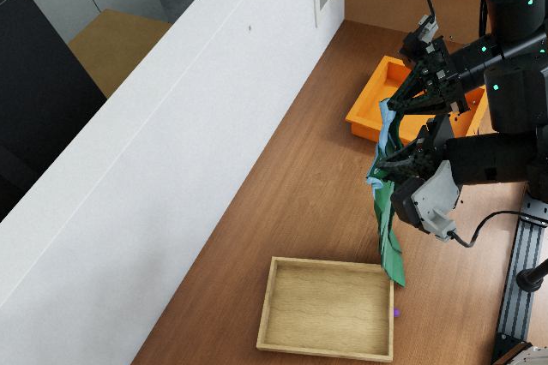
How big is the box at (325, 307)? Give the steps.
Physical size ≈ 30.7 cm
Edge pixels: (264, 301), (398, 315)
Apparent size = sqrt((398 - 264)^2 + (315 - 301)^2) = 135 px
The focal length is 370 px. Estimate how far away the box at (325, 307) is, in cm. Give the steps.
Depth = focal length * physical size / apparent size = 370 * 30.7 / 135 = 84.1 cm
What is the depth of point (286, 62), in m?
1.052
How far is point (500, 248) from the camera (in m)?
0.914
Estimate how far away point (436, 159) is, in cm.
40.9
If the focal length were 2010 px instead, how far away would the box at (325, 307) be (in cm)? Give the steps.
Depth = focal length * physical size / apparent size = 2010 * 30.7 / 135 = 457.1 cm
